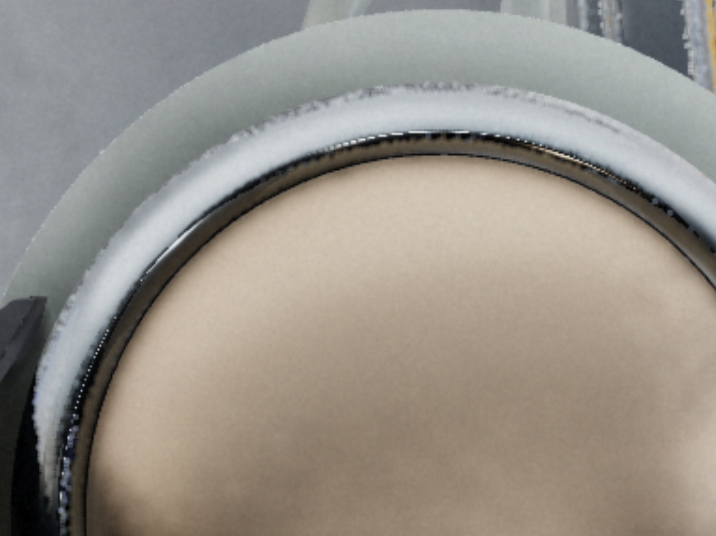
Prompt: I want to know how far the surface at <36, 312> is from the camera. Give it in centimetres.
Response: Estimated at 7.8 cm.

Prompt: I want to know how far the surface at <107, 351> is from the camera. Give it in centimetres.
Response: Estimated at 6.7 cm.

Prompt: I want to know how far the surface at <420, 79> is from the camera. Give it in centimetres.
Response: Estimated at 9.3 cm.

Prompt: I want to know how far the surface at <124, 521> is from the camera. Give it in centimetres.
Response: Estimated at 6.5 cm.

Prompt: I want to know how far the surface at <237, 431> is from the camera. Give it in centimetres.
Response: Estimated at 6.4 cm.

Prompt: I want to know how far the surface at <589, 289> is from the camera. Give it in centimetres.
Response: Estimated at 6.4 cm.

